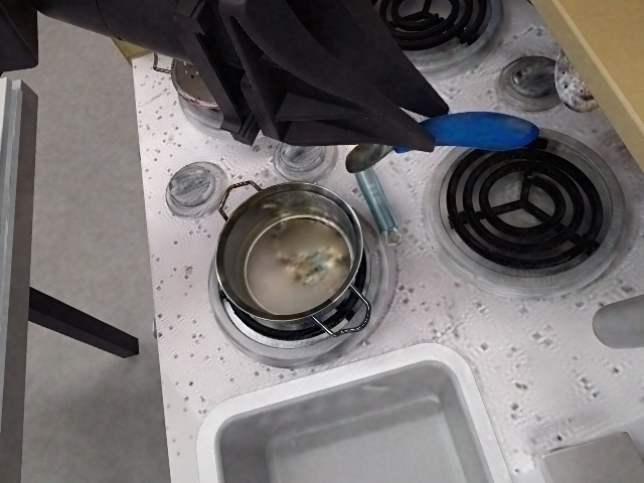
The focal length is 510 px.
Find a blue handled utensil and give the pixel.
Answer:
[484, 129]

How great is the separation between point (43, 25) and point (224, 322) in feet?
5.226

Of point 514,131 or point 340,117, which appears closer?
point 514,131

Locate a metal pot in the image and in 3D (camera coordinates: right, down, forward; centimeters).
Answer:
(304, 287), at (-1.2, 3.1, 34.8)

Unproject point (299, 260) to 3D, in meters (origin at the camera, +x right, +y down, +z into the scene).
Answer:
(-0.016, 0.013, 0.357)

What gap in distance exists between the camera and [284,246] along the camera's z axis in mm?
364

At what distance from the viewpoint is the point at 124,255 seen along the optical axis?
3.738ft

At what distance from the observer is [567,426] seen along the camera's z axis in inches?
11.86

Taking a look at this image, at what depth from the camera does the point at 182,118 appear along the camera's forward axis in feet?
1.514

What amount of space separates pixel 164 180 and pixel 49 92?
3.994 ft

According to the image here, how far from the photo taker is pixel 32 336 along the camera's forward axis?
1.095 m

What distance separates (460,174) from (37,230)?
115.5 centimetres

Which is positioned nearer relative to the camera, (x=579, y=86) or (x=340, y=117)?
(x=340, y=117)

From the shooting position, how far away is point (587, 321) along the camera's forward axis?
32.4 centimetres

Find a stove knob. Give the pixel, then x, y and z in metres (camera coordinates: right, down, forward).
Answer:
(189, 186), at (-0.107, -0.044, 0.409)

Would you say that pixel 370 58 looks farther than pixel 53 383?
No

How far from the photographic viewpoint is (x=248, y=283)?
1.173ft

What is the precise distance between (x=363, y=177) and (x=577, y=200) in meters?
0.148

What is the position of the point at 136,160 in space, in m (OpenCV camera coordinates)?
(-0.459, -0.200, 1.250)

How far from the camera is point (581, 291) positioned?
0.332 m
